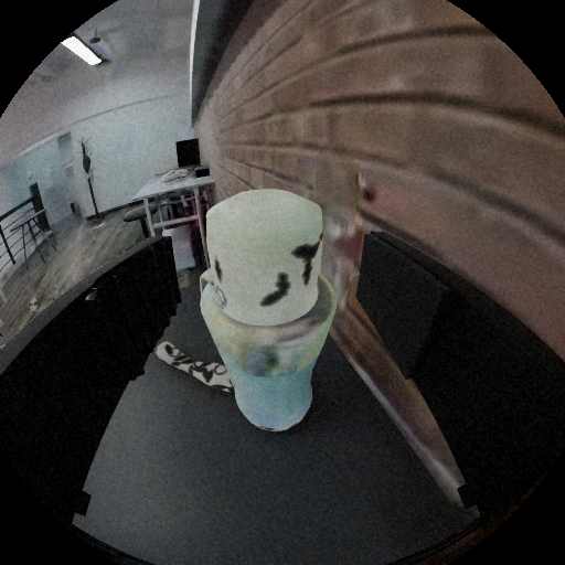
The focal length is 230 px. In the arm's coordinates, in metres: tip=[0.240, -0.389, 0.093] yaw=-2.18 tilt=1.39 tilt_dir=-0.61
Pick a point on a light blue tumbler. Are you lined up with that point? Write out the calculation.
Light blue tumbler: pixel (273, 396)
Where the gripper would land if lowered straight down: (271, 346)
Error right in the image ~ -0.002 m
Error up in the image ~ 0.006 m (measured parallel to the ground, though from here the point appears below the landing spot)
Image right, in the arm's axes = (cos(yaw), sin(yaw)) = (cos(-2.18), sin(-2.18)) = (-0.572, -0.820)
Image up, in the arm's axes = (-sin(yaw), cos(yaw)) = (0.820, -0.572)
Move = error right * image right + error up * image up = -0.002 * (-0.572, -0.820) + 0.006 * (0.820, -0.572) = (0.006, -0.002) m
Goal = tip + move = (0.240, -0.389) + (0.006, -0.002) = (0.246, -0.391) m
Distance to move = sqrt(0.006**2 + (-0.002)**2) = 0.006 m
Lined up (within 0.02 m)? 0.006 < 0.02, so yes
